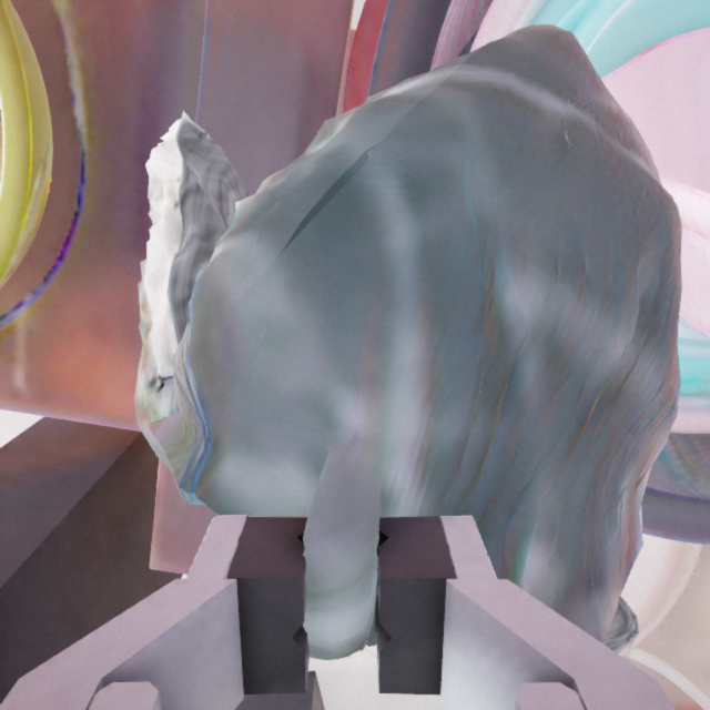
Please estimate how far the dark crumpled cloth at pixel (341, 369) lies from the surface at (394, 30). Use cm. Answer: 20.0 centimetres
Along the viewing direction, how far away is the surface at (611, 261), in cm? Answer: 9.8 centimetres
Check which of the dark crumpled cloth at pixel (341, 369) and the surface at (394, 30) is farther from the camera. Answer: the surface at (394, 30)
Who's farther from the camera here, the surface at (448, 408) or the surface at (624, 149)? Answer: the surface at (624, 149)
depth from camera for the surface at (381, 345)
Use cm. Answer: 9.2 centimetres
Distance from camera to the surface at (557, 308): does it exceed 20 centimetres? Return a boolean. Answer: false
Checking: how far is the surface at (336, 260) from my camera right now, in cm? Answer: 9.6 centimetres
